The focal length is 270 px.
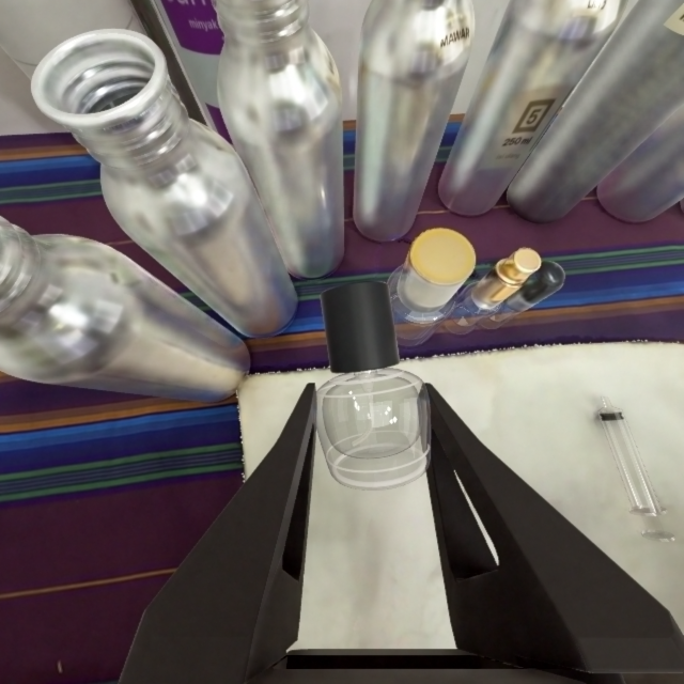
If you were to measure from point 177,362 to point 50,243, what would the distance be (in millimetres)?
59

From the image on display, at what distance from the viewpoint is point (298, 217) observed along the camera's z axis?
0.154m

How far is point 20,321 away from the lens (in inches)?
3.02

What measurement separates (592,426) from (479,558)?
0.154 m

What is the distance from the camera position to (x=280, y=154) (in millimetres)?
118

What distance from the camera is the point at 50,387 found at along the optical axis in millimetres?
205

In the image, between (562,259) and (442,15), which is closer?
(442,15)

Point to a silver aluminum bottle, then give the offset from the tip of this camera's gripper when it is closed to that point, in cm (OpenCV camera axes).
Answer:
(210,242), offset (-6.2, -5.9, -0.9)

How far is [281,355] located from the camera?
20.8 cm

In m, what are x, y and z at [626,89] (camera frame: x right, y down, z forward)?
(0.150, -0.133, 0.145)

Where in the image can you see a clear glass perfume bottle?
(367, 446)

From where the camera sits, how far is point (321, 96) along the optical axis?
0.354 feet

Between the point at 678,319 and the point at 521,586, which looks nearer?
the point at 521,586

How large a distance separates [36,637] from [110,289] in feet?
0.767

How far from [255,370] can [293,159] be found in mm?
139

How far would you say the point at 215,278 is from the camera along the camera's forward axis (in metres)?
0.126

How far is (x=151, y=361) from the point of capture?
4.36 inches

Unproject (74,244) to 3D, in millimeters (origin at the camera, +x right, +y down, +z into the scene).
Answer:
(-88, -32, 90)
